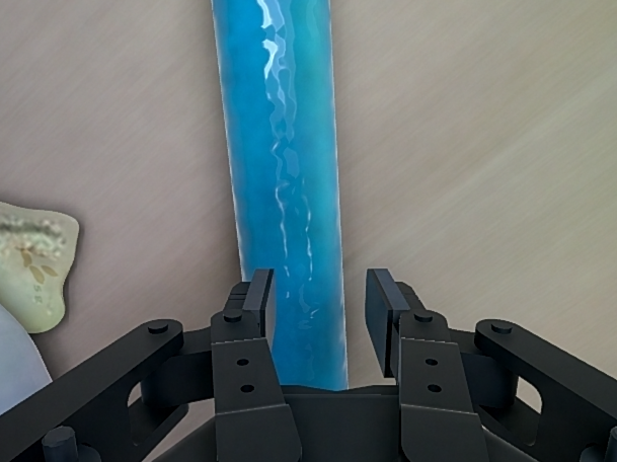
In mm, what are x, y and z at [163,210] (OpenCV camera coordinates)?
(-70, -10, 220)

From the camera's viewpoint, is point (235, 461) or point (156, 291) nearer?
point (235, 461)

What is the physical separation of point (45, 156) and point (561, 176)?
24.4 centimetres

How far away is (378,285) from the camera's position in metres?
0.15

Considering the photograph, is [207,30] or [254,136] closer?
[254,136]

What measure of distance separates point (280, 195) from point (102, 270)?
11.3 centimetres

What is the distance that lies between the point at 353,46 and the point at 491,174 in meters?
0.09

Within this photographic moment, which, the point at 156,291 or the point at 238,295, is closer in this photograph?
the point at 238,295

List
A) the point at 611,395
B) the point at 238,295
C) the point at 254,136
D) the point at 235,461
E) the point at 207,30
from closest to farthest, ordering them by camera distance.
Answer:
the point at 235,461 → the point at 611,395 → the point at 238,295 → the point at 254,136 → the point at 207,30

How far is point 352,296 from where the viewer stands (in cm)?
23.3

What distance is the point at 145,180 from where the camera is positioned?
21.6 cm

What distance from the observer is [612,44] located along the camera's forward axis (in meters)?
0.20

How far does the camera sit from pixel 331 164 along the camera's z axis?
182 mm

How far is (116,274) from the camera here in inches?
9.00

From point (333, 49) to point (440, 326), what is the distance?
5.38 inches

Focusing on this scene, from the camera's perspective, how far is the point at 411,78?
206 millimetres

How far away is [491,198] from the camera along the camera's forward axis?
0.724 feet

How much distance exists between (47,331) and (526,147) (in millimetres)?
257

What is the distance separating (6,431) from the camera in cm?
7.8

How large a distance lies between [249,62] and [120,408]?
4.71 inches

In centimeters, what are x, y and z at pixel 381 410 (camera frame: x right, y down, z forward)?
(1.4, 3.4, 8.6)

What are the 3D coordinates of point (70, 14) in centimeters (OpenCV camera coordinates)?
(-10.4, -9.4, 19.7)

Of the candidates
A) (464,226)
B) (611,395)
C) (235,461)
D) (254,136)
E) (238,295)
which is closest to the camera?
(235,461)
